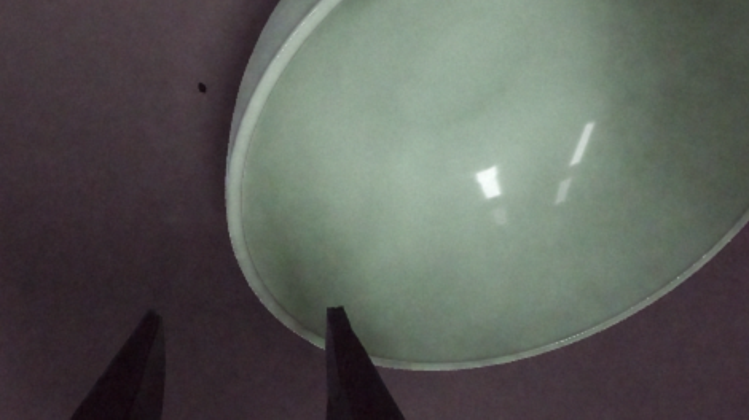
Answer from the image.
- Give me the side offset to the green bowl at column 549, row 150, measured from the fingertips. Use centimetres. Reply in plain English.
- My estimate is 8.5 centimetres right.
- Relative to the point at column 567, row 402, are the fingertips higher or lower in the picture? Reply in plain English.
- The fingertips are higher in the picture.
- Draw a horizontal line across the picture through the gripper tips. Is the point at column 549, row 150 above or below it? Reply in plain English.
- In the picture, the point at column 549, row 150 is above the gripper tips.
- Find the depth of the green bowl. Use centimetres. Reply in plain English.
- It's 22.6 centimetres away.
